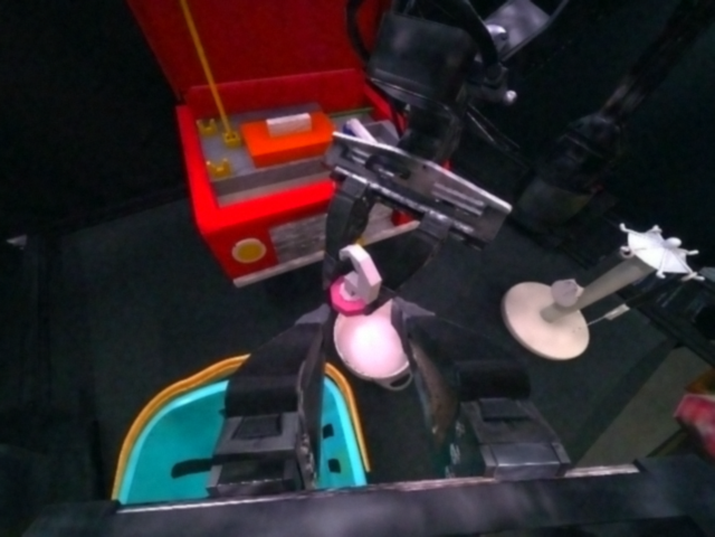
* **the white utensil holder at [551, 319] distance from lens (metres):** 0.411
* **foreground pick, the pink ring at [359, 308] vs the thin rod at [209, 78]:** pink ring
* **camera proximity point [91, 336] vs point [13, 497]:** point [13, 497]
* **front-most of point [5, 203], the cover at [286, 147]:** cover at [286, 147]
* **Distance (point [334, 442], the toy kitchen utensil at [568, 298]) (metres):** 0.352
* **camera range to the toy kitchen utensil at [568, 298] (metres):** 0.352
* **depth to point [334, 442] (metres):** 0.258
